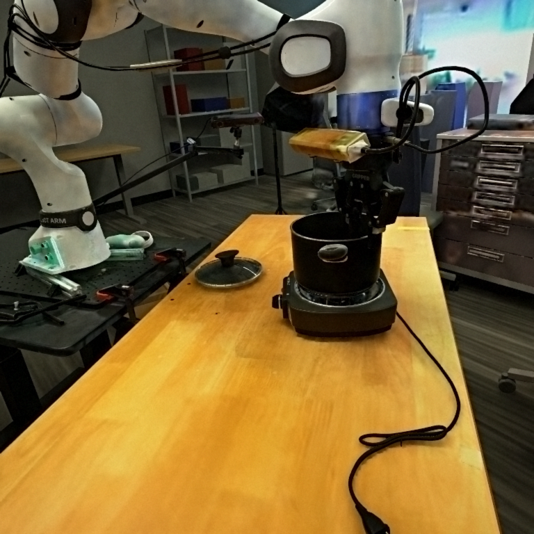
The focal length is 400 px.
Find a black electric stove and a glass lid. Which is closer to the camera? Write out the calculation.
Black electric stove: pixel (355, 317), depth ≈ 67.9 cm
Glass lid: pixel (230, 276), depth ≈ 93.5 cm
Comparison: 67.9 < 93.5
Closer: black electric stove
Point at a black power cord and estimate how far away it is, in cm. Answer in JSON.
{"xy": [377, 523], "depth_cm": 39.5}
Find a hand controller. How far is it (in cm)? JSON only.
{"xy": [133, 242], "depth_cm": 116.8}
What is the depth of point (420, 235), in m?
1.148
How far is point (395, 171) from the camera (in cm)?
192.1
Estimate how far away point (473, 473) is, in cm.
45.8
